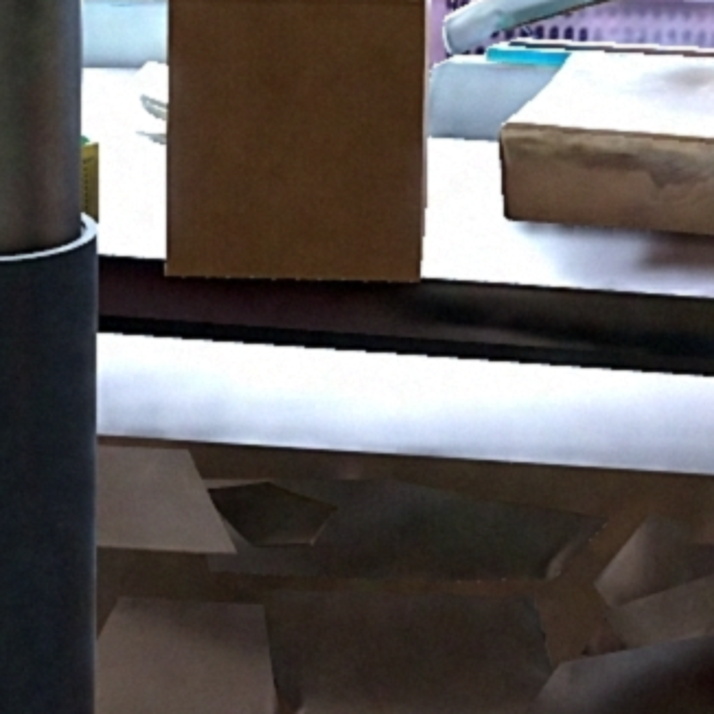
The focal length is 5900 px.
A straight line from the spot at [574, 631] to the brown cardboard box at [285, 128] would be 61 cm long.
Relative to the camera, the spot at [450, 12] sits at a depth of 447 cm.
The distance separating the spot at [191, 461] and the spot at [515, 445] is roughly 28 cm.
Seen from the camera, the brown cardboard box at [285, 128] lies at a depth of 395 cm.
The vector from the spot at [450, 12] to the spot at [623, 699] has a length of 68 cm.
